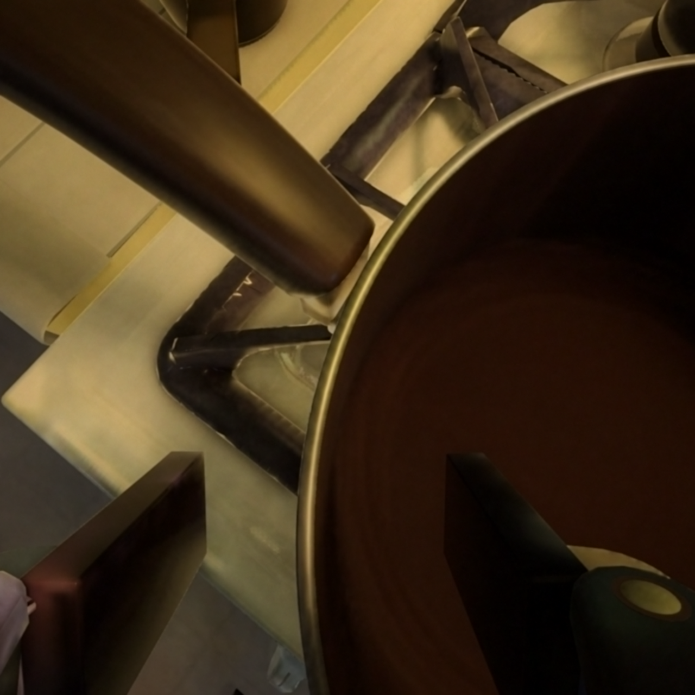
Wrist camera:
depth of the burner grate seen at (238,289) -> 18.2cm.
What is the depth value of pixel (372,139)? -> 20.3cm.
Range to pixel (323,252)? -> 7.3cm.
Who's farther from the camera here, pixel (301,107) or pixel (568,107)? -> Pixel (301,107).
